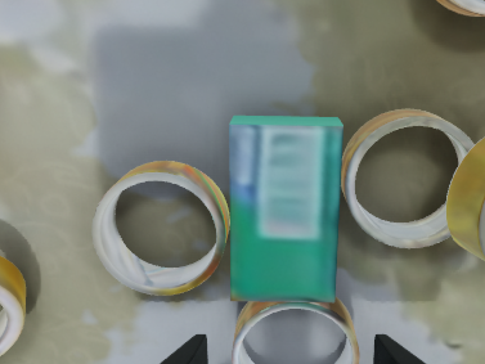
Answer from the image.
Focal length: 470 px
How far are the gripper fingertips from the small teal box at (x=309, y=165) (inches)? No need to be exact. 2
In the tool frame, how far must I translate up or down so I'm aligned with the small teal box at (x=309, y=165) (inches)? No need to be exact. up 2
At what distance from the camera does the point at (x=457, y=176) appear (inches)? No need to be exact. 5
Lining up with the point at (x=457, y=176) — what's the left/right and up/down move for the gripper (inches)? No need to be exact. right 2, up 2
